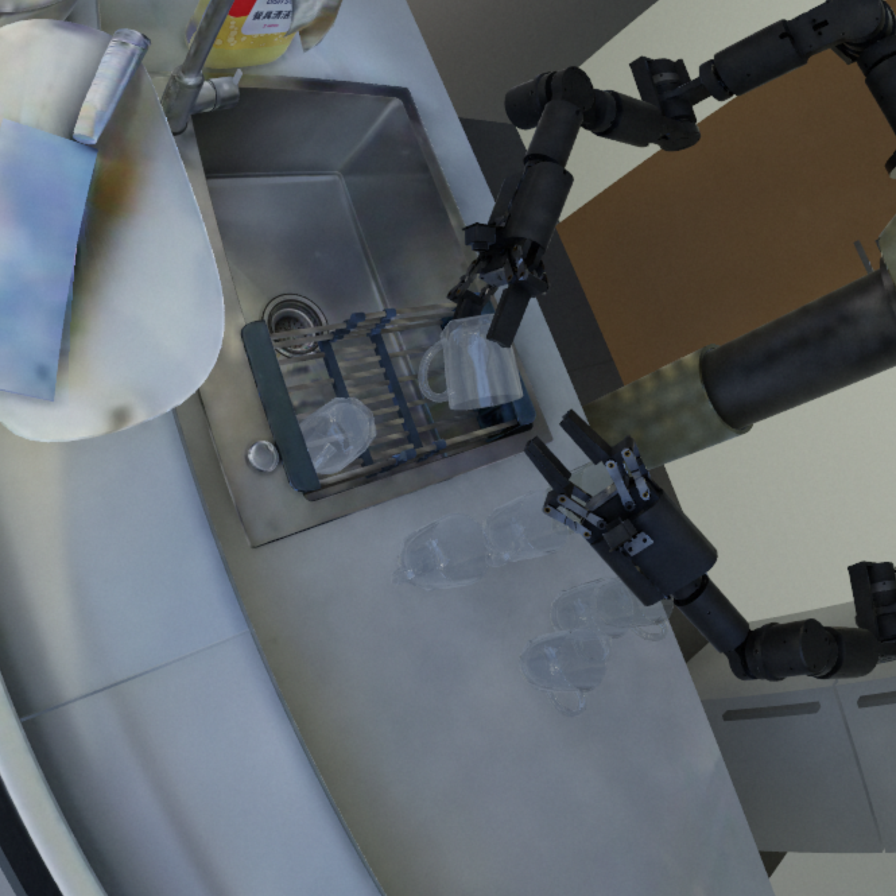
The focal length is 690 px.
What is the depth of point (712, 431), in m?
1.07
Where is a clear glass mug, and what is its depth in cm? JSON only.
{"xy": [495, 373], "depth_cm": 65.9}
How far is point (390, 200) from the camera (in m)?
1.03
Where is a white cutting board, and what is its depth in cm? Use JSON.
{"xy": [120, 321], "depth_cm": 36.3}
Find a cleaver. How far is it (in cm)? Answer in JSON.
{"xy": [12, 310], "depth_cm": 31.5}
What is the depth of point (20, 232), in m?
0.33
